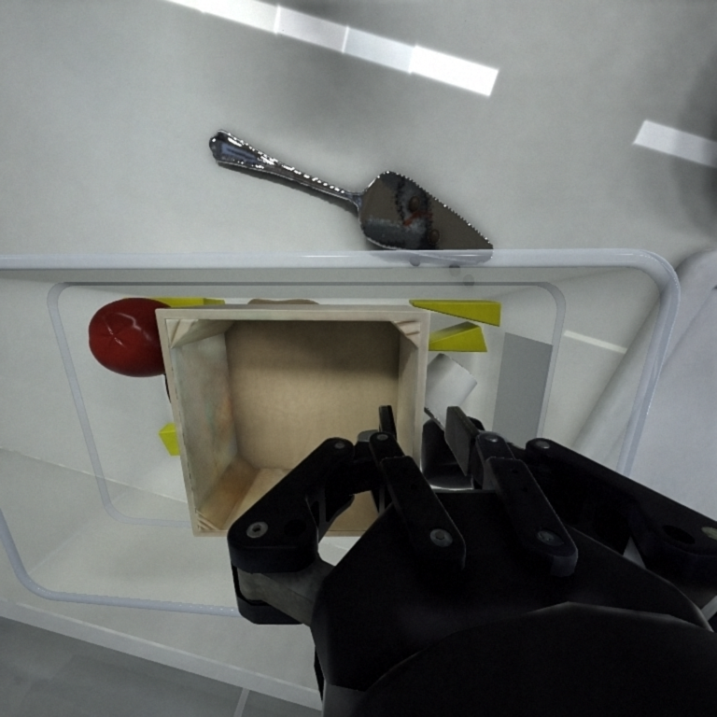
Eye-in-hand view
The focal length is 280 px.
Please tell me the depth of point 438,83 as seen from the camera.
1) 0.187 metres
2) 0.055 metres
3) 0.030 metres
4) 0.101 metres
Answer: 1
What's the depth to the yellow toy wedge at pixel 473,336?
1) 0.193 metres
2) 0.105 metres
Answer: 1
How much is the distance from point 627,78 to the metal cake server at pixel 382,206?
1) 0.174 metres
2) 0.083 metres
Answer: 1
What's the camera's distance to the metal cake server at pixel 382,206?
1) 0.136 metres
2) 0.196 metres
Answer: 2
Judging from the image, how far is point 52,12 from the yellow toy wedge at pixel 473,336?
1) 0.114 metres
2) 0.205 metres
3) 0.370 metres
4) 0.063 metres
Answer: 3
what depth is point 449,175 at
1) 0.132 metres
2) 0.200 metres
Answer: 2
